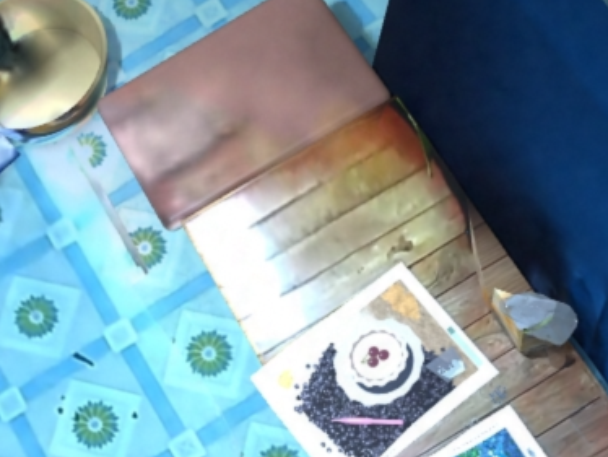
Question: Distance from the surface at (568,161) to the round gold container at (7,70)? Reply in plain English.
Answer: The direct distance between the round gold container at (7,70) and the surface at (568,161) works out to 141 centimetres.

Question: Checking: how far is the round gold container at (7,70) from my camera right now? Reply in plain English.
Answer: From where the picture was taken, the round gold container at (7,70) is about 251 centimetres away.

Question: Assess if the surface at (438,330) is at a larger distance from the camera than the surface at (555,64).
Answer: Yes

